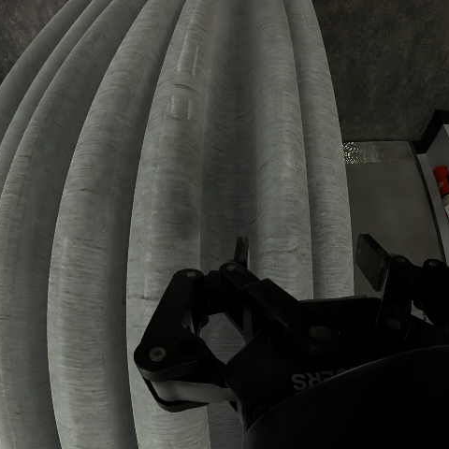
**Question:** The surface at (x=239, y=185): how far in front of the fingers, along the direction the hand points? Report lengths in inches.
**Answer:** approximately 5.9 in

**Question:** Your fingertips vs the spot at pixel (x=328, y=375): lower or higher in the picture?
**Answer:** higher

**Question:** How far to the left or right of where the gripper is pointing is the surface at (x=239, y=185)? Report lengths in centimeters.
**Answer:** 4.7 cm to the left

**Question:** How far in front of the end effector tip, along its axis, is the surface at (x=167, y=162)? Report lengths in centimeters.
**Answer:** approximately 3.1 cm

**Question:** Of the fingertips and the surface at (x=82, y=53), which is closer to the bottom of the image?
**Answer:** the fingertips

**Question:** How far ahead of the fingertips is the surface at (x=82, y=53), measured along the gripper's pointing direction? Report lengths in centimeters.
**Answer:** approximately 18.7 cm

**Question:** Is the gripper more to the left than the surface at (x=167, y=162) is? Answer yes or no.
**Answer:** no

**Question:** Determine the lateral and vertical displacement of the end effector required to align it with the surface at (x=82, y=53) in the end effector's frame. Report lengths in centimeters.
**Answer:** 28.2 cm to the left, 21.4 cm up

